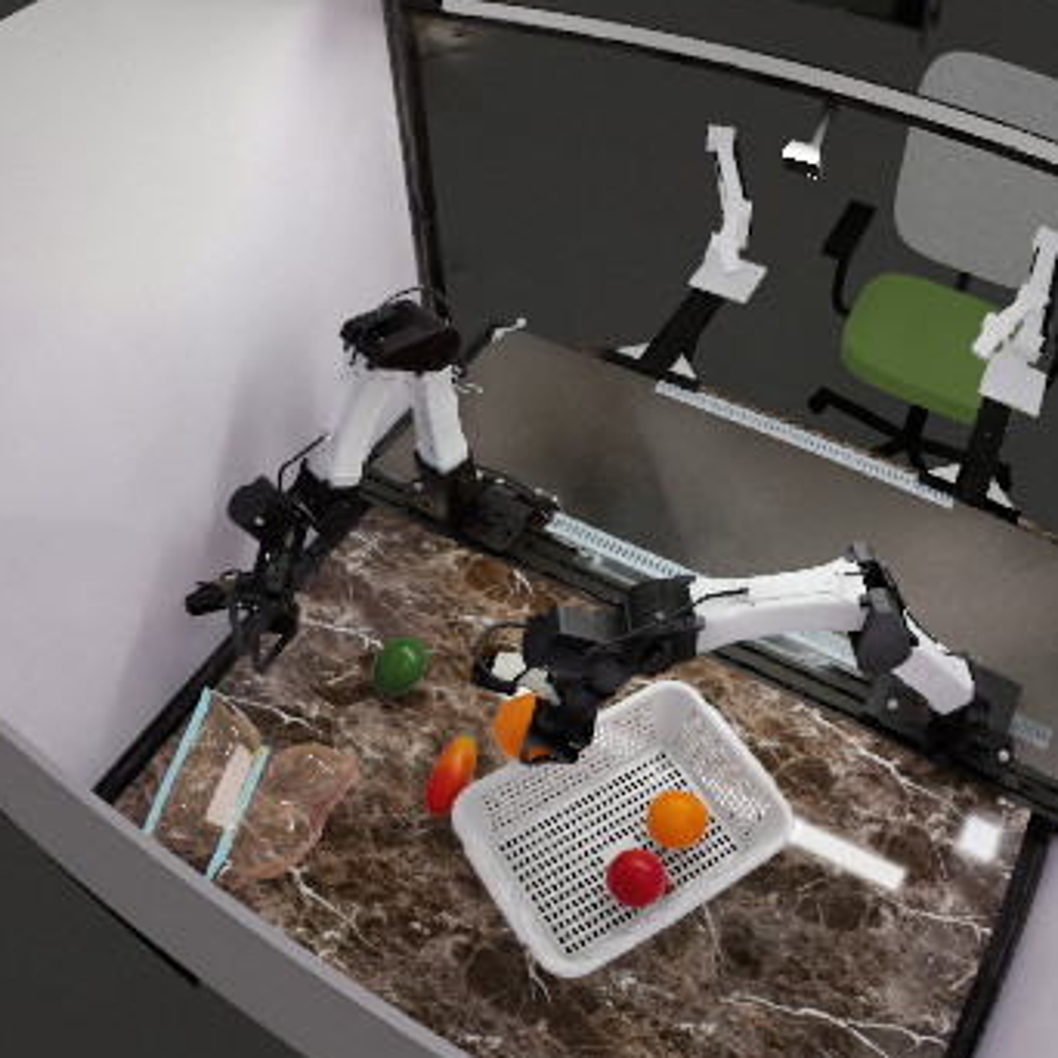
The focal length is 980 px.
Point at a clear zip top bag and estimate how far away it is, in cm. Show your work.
Location: (289, 812)
Edges: (170, 765), (321, 833)
Size in pixels = sqrt((321 - 170)^2 + (833 - 765)^2) = 166 px
Actual size: about 20.5 cm
Distance = focal length * actual size / size in pixels = 980 * 20.5 / 166 = 121.0 cm
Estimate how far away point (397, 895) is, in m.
1.176
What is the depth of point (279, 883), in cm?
119.9
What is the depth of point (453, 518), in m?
1.503
